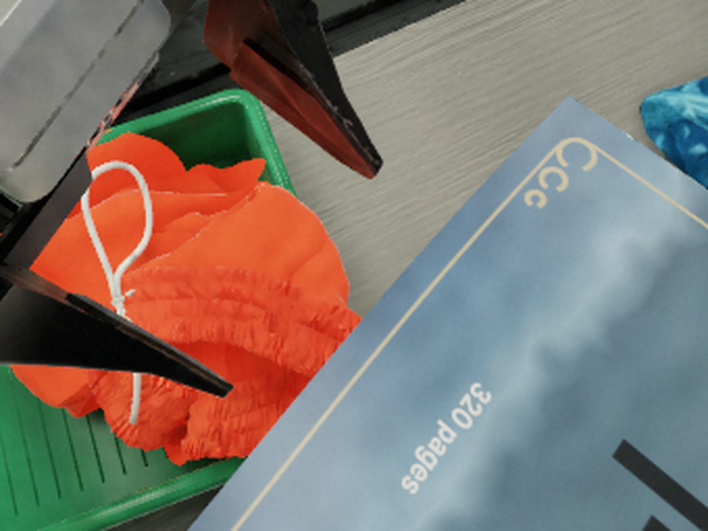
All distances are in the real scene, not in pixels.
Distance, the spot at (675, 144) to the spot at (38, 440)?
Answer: 50.5 centimeters
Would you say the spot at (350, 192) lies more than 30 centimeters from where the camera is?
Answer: yes
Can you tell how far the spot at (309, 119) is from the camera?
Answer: 26.0 centimeters
